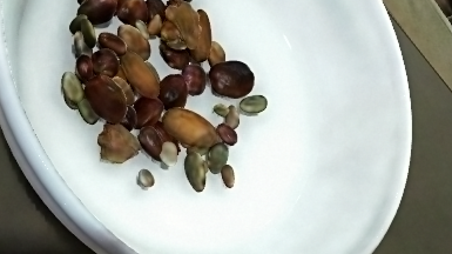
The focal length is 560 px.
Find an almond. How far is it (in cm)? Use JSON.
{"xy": [129, 62], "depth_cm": 20.6}
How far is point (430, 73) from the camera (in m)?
0.39
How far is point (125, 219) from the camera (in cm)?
18.6
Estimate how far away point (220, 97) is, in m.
0.24
